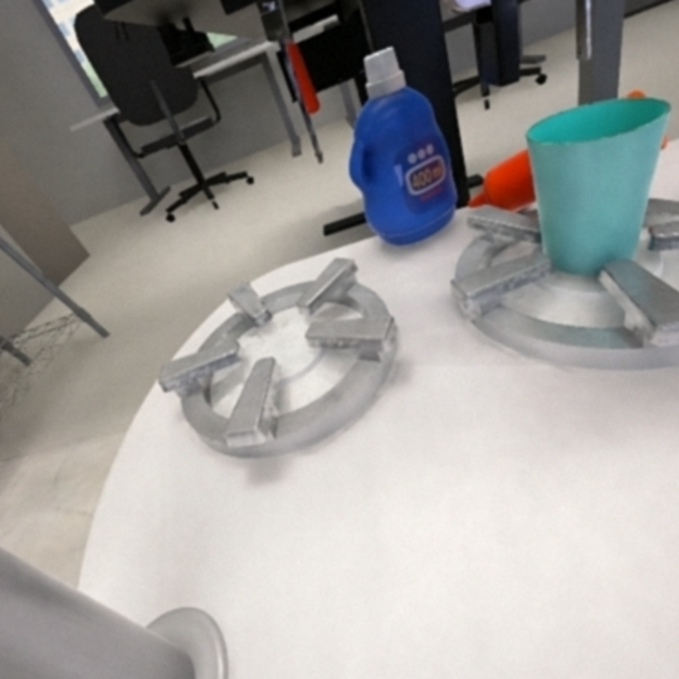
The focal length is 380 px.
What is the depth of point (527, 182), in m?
0.237
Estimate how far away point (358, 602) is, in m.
0.119
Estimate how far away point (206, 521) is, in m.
0.160
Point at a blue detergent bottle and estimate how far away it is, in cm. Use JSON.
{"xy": [393, 132], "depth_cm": 24.3}
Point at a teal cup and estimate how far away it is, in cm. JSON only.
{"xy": [584, 161], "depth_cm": 14.8}
